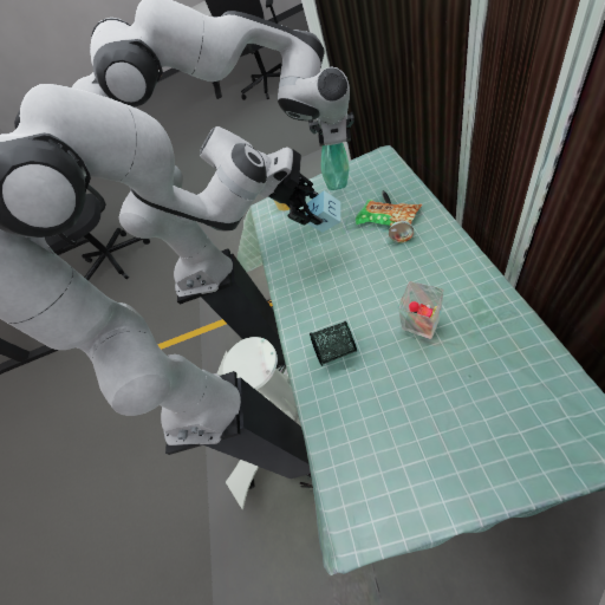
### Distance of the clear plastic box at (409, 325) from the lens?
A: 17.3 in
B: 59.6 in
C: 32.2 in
C

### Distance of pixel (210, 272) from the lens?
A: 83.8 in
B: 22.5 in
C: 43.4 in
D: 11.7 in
C

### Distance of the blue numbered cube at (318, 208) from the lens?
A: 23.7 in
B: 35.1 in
B

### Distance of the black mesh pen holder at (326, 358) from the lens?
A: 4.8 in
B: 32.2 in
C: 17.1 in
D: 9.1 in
B

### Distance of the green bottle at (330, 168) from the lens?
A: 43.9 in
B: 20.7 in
A

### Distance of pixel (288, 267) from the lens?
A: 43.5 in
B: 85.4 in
A

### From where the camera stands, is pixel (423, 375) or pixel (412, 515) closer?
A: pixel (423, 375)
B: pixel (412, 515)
B

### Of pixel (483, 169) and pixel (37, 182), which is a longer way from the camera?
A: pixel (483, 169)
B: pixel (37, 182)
A

